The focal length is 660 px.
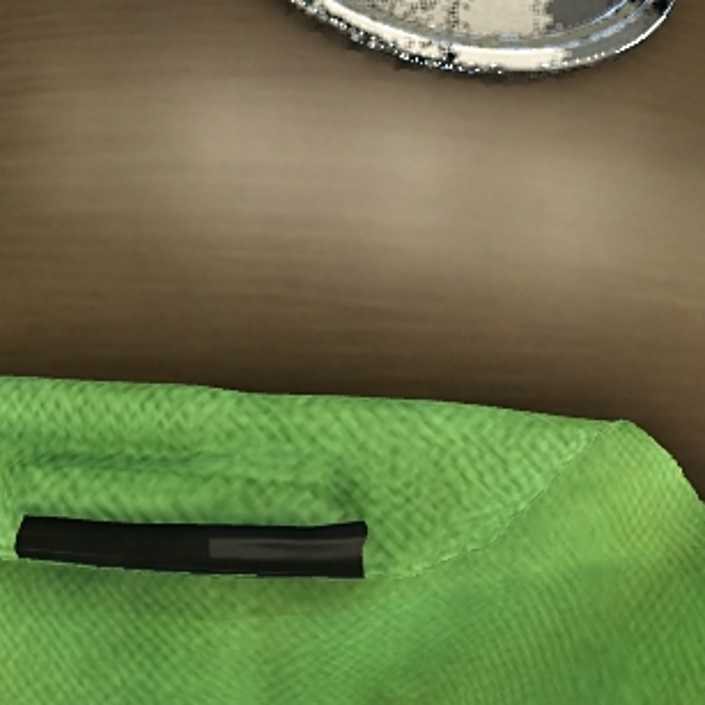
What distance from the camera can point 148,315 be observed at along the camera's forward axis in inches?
4.11

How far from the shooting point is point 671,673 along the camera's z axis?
0.081 m

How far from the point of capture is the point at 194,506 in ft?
0.265

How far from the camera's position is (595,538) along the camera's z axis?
3.62 inches

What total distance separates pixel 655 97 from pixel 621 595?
0.090 meters

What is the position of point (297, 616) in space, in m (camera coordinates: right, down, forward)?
(-0.007, 0.035, 0.083)

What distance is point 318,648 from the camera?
0.279 feet

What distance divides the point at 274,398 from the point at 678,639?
0.070 metres

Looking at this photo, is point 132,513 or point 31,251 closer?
point 132,513

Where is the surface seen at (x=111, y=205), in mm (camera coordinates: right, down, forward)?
(-40, -26, 105)

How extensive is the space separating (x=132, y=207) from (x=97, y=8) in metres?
0.043

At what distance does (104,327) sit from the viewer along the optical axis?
104 mm

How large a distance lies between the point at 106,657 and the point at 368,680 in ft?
0.131

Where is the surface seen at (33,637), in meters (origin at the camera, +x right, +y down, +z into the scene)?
(-0.048, 0.042, 0.084)

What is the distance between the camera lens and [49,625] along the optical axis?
0.085m

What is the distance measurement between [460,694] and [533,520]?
0.032 m

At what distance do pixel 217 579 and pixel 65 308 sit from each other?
0.174 ft

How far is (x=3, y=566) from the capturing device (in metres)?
0.089

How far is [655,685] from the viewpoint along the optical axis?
81 mm
